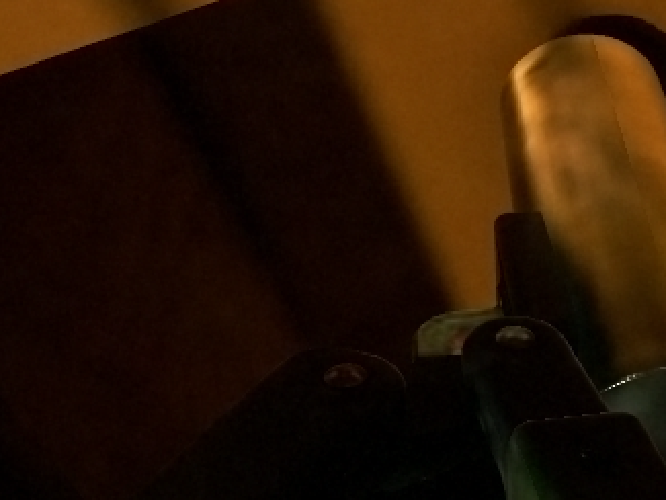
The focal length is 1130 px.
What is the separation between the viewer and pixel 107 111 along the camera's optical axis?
0.616 feet

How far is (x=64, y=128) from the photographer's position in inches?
6.76

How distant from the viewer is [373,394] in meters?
0.114

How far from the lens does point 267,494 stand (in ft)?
0.331

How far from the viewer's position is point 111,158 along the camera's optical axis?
184 mm

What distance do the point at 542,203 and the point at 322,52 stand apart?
65 mm

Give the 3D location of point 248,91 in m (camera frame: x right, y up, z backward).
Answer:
(-0.016, 0.030, -0.215)

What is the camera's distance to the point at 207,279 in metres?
0.209

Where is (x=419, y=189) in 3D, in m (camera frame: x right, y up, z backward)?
(0.017, 0.012, -0.229)

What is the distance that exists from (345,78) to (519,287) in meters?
0.086

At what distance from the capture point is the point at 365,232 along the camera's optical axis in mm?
236

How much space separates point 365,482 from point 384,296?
132 millimetres

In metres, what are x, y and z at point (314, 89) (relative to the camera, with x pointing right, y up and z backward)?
(-0.003, 0.031, -0.215)

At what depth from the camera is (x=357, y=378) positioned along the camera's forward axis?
116 millimetres

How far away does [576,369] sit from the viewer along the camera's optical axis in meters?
0.114
